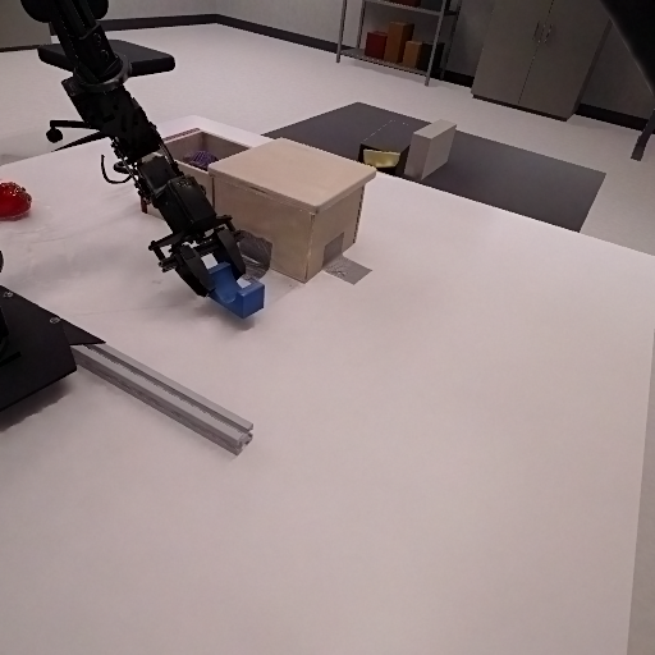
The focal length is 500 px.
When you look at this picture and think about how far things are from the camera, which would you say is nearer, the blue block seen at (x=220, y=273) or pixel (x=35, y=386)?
Pixel (x=35, y=386).

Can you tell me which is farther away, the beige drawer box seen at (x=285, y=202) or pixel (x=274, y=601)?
The beige drawer box seen at (x=285, y=202).

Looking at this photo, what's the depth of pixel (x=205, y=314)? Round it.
52cm.

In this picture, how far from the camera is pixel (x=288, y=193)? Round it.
53cm.

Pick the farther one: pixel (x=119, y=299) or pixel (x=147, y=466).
Pixel (x=119, y=299).

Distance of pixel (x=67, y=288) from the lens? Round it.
53cm.

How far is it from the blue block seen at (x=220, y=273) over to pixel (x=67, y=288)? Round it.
17cm.

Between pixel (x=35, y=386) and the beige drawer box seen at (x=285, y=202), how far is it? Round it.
29cm.

